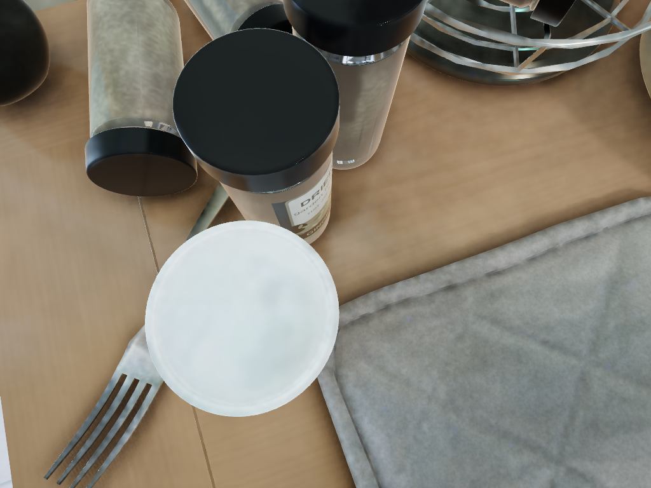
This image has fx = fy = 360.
### Which is closest to the camera between the fork at column 138, row 352 and the spot at pixel column 77, row 21?
A. the fork at column 138, row 352 B. the spot at pixel column 77, row 21
A

### Okay, the spot at pixel column 65, row 192 versus the spot at pixel column 278, row 103: which one's closer to the camera?
A. the spot at pixel column 65, row 192 B. the spot at pixel column 278, row 103
B

### From where the camera sits, does the spot at pixel column 479, row 58 lie nearer than the spot at pixel column 355, row 457?
A. No B. Yes
A

### Calculate the distance from the fork at column 138, row 352 to the spot at pixel column 77, row 21.
A. 884 millimetres B. 411 millimetres C. 191 millimetres
C

### does the camera sit more than 70 millimetres from the spot at pixel column 523, row 405
A. No B. Yes
B

### Where along the depth axis is the spot at pixel column 54, row 251, counting from the camera?
A. 280 millimetres B. 175 millimetres C. 109 millimetres D. 68 millimetres
B

### If I drew a straight line from the spot at pixel column 278, row 103 to the spot at pixel column 523, row 405, how long would it be?
A. 91 millimetres B. 150 millimetres C. 55 millimetres D. 248 millimetres
B

